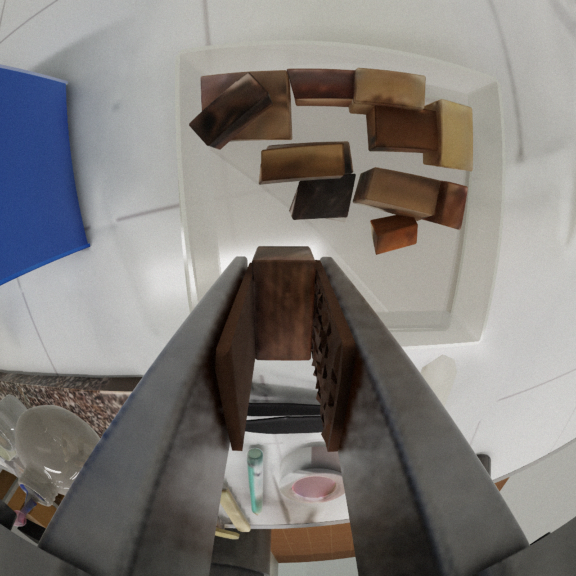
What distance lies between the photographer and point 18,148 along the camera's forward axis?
74 mm

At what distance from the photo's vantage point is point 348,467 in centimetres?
4.1

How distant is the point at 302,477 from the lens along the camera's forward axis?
16.6 centimetres

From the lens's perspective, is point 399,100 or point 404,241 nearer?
point 399,100

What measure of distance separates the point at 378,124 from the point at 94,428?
25.1 cm

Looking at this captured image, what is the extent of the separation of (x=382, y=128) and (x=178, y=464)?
0.12 m

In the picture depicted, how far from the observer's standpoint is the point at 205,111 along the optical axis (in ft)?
0.27

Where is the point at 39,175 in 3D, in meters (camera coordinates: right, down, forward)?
(-0.109, -0.050, 0.090)

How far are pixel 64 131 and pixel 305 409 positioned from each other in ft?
0.65

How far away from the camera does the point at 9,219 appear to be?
0.07 metres

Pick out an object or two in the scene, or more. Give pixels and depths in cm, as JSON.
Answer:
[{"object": "clear rectangular tray", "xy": [462, 247], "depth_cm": 12.3}, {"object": "black tweezers", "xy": [309, 425], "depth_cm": 16.0}, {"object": "wooden block", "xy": [237, 102], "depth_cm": 8.2}]

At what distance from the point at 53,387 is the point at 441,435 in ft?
0.75

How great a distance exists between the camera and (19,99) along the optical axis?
2.64 inches

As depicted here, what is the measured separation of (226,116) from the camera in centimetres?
8.4

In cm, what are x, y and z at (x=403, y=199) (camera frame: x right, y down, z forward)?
(4.4, -3.3, 10.2)

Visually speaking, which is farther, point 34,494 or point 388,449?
point 34,494

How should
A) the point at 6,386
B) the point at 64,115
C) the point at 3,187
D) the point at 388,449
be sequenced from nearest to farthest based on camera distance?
1. the point at 388,449
2. the point at 3,187
3. the point at 64,115
4. the point at 6,386

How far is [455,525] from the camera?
0.56 inches
